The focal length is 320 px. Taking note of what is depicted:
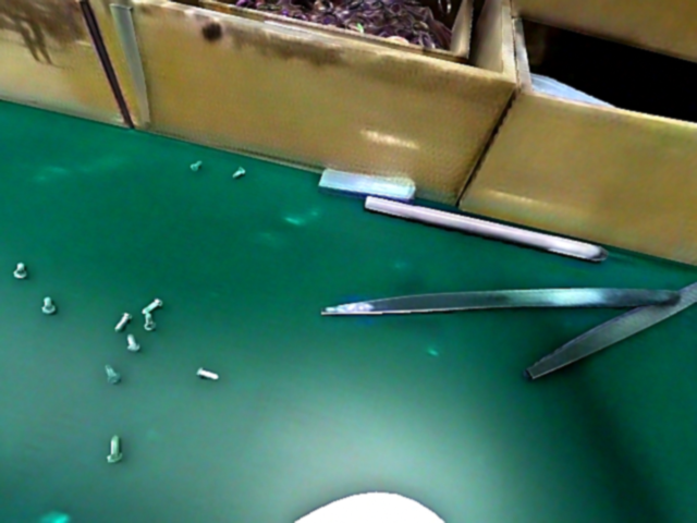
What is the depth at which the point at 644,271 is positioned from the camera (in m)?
0.164

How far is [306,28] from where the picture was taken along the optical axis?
0.657ft

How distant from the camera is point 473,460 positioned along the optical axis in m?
0.108

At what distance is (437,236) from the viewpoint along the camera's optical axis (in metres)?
0.166

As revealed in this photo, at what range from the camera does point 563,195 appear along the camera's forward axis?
16.1cm

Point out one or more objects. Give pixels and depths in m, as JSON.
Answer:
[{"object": "cardboard bin", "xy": [327, 121], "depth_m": 0.167}, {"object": "steel tweezers", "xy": [613, 328], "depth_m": 0.137}, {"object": "small pale rectangular strip", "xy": [343, 183], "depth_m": 0.176}, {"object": "white pen", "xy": [416, 214], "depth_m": 0.166}]

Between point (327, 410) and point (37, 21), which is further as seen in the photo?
point (37, 21)

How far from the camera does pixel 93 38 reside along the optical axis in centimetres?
16.4

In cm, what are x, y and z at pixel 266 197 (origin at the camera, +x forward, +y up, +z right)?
(17.3, 3.4, -4.4)

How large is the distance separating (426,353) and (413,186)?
92mm

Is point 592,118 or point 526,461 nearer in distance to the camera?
point 526,461

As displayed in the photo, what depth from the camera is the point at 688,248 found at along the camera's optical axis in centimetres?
16.4

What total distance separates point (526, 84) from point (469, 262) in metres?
0.081

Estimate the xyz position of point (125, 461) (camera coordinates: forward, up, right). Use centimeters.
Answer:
(10.0, -6.2, -6.9)

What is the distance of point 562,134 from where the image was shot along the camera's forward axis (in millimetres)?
143

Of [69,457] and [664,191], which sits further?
[664,191]

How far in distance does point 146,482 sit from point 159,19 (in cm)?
19.0

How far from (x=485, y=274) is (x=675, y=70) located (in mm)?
289
